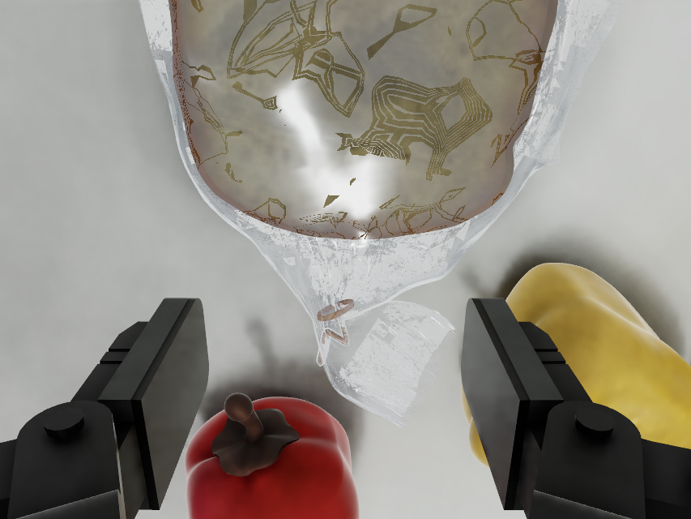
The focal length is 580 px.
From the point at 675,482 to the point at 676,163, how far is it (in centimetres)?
16.0

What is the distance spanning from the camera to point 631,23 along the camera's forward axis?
18.5 centimetres

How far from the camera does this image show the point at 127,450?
85mm

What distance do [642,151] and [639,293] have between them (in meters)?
0.057

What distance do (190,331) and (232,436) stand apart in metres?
0.111

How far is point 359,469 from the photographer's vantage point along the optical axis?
258 mm

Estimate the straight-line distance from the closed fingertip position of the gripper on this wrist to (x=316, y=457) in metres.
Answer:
0.093

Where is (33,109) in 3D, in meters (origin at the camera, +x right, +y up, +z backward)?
(-0.104, 0.050, -0.191)

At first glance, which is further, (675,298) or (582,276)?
(675,298)

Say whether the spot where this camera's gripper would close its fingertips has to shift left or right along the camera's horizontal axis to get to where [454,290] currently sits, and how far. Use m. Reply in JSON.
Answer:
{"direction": "right", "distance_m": 0.044}

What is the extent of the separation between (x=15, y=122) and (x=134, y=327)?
0.393ft

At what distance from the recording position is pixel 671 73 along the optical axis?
7.54 inches

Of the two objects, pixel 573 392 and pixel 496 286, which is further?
pixel 496 286

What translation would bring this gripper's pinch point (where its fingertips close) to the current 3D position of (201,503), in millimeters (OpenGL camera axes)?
(-46, -64, -70)

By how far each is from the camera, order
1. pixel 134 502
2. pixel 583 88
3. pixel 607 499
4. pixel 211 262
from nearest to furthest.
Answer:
pixel 607 499, pixel 134 502, pixel 583 88, pixel 211 262

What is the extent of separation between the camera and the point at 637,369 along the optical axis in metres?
0.168

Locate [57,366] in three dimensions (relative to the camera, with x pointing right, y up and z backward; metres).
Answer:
(-0.116, -0.043, -0.232)

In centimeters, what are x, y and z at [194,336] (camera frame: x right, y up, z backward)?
(-3.0, -1.6, -11.6)

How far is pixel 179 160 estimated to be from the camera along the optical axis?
19.9 cm

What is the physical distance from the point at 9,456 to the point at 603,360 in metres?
0.150

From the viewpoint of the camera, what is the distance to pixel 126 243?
212mm

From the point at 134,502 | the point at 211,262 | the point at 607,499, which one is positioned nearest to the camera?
the point at 607,499

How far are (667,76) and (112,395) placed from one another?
0.194 meters

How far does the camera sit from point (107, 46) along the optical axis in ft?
0.603

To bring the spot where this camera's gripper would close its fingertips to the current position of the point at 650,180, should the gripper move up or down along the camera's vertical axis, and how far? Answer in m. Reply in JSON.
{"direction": "up", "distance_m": 0.046}

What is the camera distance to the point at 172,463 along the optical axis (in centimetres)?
10.2
